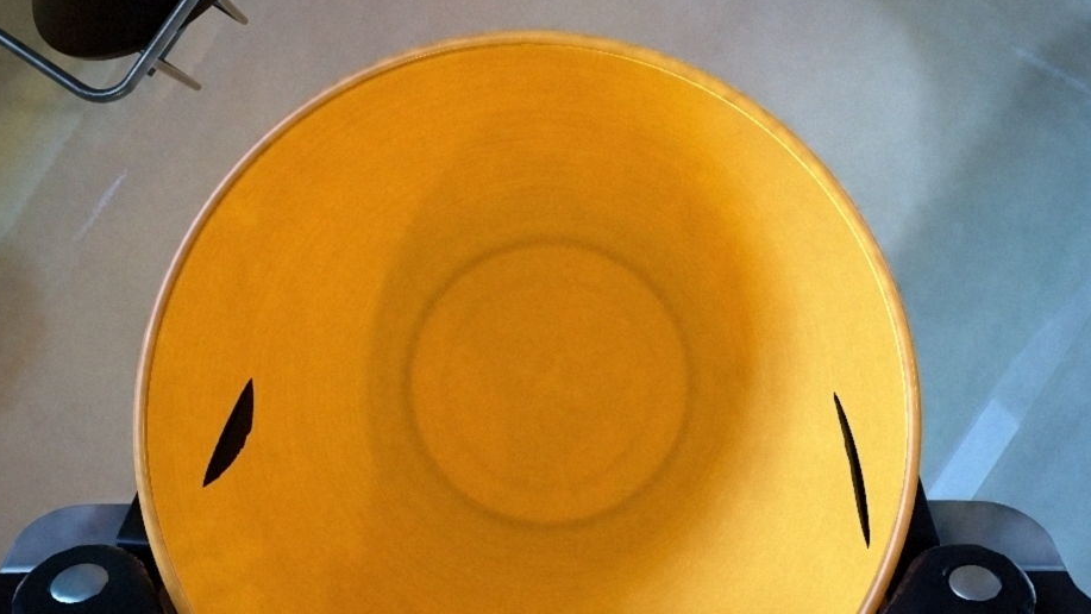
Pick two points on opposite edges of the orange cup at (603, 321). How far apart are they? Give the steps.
Actual size ~ 7.5 cm
Edge pixels: (147, 321), (907, 321)
Size in pixels = 907 - 147 = 760 px
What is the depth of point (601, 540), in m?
0.211
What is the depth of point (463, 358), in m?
0.213
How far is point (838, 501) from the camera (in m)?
0.151
